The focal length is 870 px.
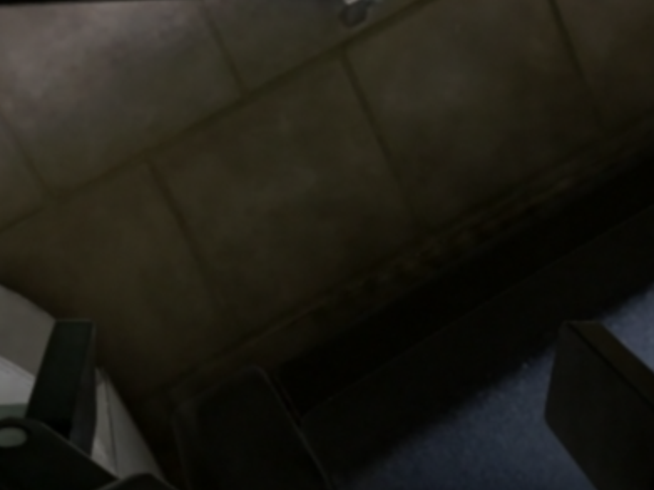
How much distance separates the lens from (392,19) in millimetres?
1234

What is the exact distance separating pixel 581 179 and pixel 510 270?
0.749 ft

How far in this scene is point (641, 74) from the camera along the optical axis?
4.440ft

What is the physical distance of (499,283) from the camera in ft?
3.91

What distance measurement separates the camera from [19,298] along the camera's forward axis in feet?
3.59

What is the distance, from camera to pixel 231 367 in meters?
1.26

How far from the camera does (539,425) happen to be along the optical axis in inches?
35.72

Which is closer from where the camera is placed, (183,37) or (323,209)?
(183,37)

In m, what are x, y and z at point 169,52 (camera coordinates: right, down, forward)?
(-0.209, -0.255, 1.157)

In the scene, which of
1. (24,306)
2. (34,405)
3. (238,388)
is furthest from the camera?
(238,388)

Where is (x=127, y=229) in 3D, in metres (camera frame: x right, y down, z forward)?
(-0.274, -0.021, 1.184)

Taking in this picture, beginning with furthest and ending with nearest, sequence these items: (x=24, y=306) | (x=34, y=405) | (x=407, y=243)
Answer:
(x=407, y=243), (x=24, y=306), (x=34, y=405)

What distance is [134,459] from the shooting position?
1055mm

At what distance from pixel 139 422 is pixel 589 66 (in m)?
0.82

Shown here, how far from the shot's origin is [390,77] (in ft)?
4.10

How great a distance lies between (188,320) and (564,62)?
649 mm

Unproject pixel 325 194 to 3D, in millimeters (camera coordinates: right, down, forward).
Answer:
(-4, -70, 1254)

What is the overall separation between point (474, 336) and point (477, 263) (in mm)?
329

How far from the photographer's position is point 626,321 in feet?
2.98

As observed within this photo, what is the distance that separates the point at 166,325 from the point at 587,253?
1.849 feet

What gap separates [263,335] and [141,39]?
1.469 feet

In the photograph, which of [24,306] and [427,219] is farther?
[427,219]

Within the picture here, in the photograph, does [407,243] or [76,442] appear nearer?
[76,442]
